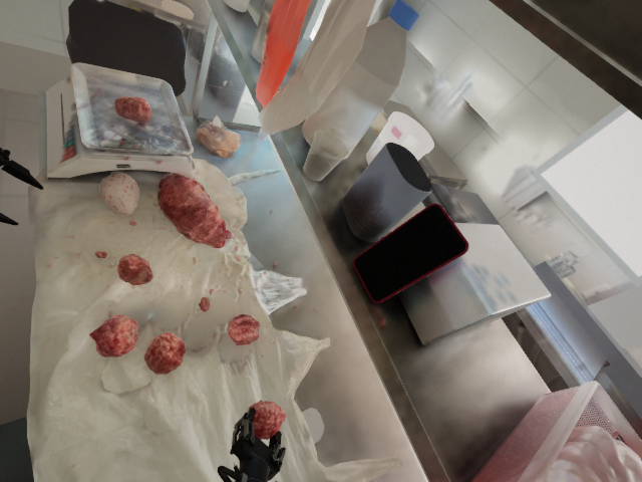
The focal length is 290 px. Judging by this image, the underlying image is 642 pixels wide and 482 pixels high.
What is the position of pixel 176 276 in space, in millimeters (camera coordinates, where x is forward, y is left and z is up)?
(748, 368, -91)

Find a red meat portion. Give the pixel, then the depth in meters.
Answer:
(263, 421), 0.581 meters

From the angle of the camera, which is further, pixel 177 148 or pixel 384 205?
pixel 177 148

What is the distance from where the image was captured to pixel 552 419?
1.327 ft

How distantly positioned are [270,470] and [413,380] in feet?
1.009

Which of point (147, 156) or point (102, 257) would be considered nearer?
point (102, 257)

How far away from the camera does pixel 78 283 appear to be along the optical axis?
637 mm

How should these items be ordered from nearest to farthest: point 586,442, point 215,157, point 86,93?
point 586,442
point 86,93
point 215,157

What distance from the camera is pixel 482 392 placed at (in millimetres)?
452

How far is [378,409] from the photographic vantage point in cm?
81.1

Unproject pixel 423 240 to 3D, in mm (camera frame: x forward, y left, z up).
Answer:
(408, -143, 1)

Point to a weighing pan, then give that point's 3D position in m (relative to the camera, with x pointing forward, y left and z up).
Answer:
(163, 140), at (0.836, 0.449, 0.287)

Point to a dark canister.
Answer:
(389, 172)

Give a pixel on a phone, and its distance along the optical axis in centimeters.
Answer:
(423, 241), 40.8 centimeters

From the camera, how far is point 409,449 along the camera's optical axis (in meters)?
0.788

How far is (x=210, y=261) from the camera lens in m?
0.814

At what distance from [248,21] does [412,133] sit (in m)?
0.596

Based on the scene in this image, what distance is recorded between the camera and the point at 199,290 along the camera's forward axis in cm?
75.4

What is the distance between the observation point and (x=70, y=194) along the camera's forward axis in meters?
0.738

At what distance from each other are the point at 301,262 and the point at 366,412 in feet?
1.544

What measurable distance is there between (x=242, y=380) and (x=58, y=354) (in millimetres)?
355
